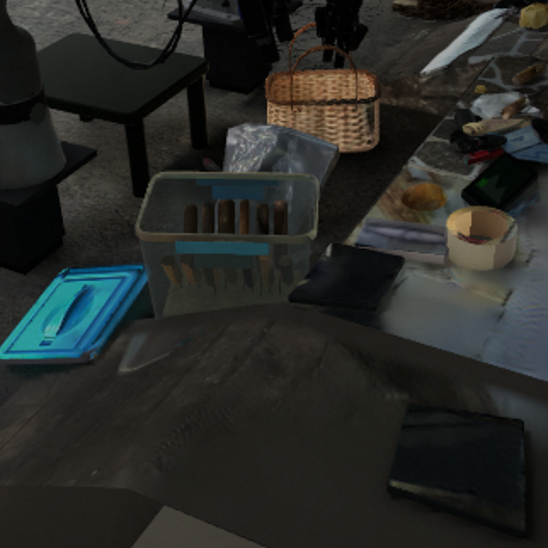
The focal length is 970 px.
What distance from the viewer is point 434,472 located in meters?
1.043

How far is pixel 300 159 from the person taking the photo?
1701mm

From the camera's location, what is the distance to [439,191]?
1.467m

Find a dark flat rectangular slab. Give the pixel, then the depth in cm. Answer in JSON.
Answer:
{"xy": [489, 450], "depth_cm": 106.6}

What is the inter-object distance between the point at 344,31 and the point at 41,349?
86.0 centimetres

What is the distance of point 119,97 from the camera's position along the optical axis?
1.779m

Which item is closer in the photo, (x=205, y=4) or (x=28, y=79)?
(x=28, y=79)

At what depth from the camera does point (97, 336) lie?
4.721 ft

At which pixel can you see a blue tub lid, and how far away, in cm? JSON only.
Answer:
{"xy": [97, 293], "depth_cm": 155.3}

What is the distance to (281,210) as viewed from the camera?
4.847 ft

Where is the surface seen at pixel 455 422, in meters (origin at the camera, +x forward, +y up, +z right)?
(1.100, -0.168, 0.205)

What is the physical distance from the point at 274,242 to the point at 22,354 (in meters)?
0.418

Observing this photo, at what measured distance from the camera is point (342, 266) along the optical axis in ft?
4.449

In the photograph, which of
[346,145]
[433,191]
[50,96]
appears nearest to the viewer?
[433,191]

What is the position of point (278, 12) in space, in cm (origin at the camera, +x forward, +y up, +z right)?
(130.2, 35.6, 0.6)

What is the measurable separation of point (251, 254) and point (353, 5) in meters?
0.706

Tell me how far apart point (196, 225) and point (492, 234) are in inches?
17.67

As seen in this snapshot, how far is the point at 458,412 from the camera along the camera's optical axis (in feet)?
3.651

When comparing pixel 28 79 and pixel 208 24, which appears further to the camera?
pixel 208 24
